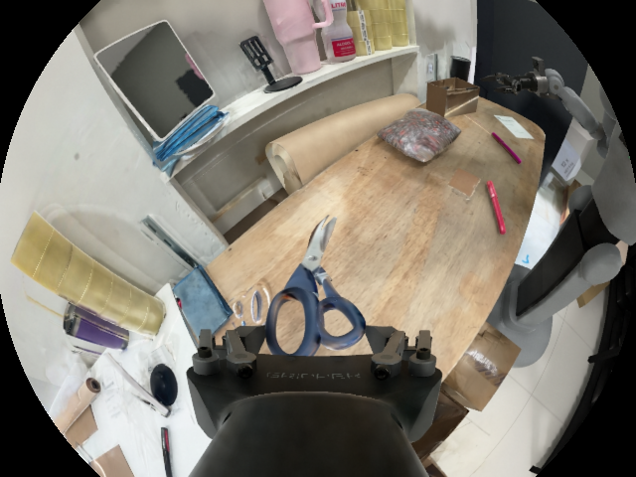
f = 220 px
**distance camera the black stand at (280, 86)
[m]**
0.381 metres.

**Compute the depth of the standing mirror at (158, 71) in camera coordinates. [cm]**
22.8 centimetres.

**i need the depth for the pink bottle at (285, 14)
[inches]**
11.1 inches.

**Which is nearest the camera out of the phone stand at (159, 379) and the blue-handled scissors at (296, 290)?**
The blue-handled scissors.

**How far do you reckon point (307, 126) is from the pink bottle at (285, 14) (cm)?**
28.4 centimetres.

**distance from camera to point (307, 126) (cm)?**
50.0 centimetres.

